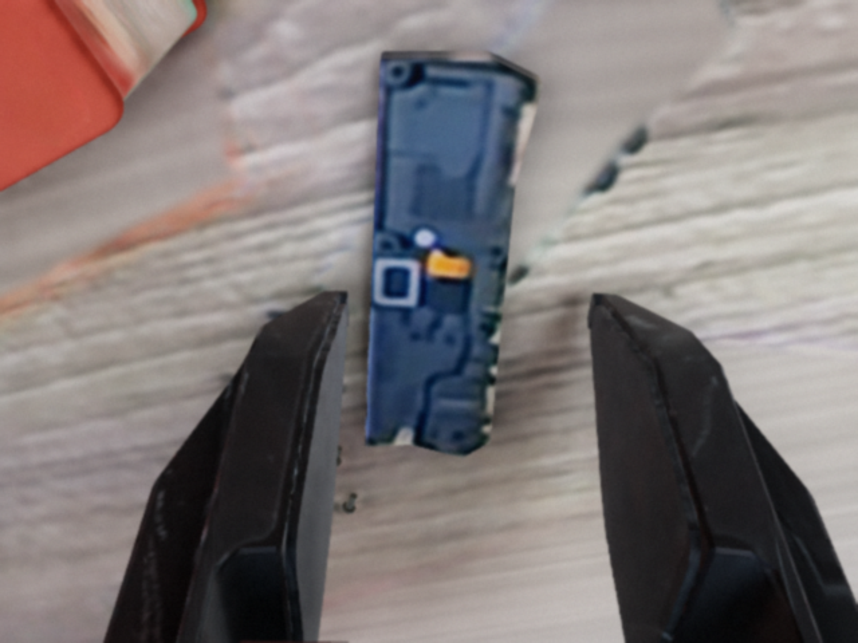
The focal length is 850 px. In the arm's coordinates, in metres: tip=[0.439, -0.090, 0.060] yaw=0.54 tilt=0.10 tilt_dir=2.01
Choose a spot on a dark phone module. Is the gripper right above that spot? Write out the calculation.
Dark phone module: pixel (467, 113)
Going straight down, the gripper lands at: (468, 292)
Gap right in the image ≈ -0.002 m
Gap up in the image ≈ 0.027 m
Image right, in the arm's axes = (cos(yaw), sin(yaw)) = (cos(0.54), sin(0.54)) = (0.858, 0.514)
Image up, in the arm's axes = (-sin(yaw), cos(yaw)) = (-0.514, 0.858)
Move = gap right · image right + gap up · image up = -0.002 · (0.858, 0.514) + 0.027 · (-0.514, 0.858) = (-0.016, 0.022) m
New position = tip + move = (0.439, -0.090) + (-0.016, 0.022) = (0.423, -0.068) m
Length of the move = √((-0.016)² + 0.022²) = 0.027 m
Lined up (within 0.02 m)? 0.027 ≥ 0.02, so no
